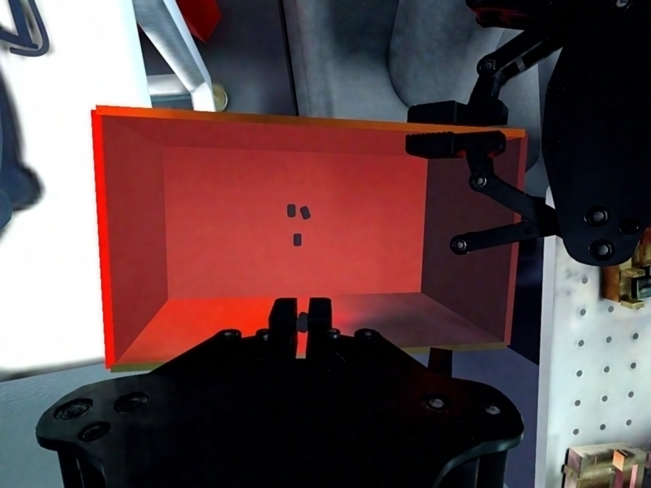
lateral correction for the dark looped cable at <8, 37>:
left
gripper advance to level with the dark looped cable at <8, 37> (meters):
0.110
